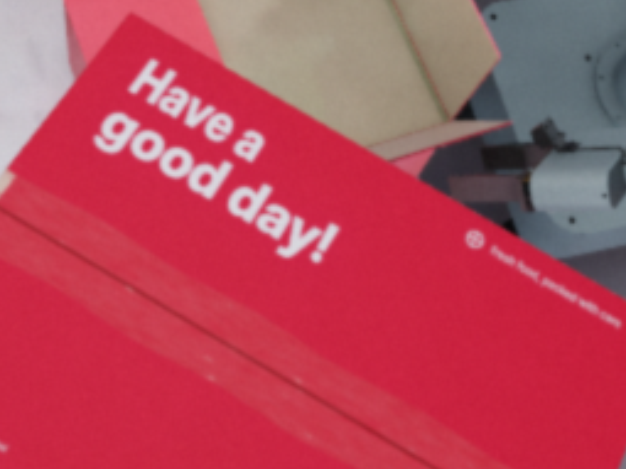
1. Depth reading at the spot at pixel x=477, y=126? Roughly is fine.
Somewhere near 1.25 m.
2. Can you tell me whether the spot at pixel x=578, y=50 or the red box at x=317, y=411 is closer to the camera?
That's the red box at x=317, y=411.
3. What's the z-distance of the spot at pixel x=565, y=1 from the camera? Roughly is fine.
About 2.14 m from the camera.
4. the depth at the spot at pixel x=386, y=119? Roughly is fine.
That's 1.36 m.
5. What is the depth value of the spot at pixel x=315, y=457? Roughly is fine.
Its depth is about 0.62 m.
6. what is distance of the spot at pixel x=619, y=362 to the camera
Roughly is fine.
Its depth is about 0.67 m.
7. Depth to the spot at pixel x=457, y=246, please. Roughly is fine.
It's roughly 0.68 m from the lens.
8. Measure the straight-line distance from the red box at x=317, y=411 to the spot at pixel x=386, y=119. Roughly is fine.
Roughly 0.77 m in a straight line.
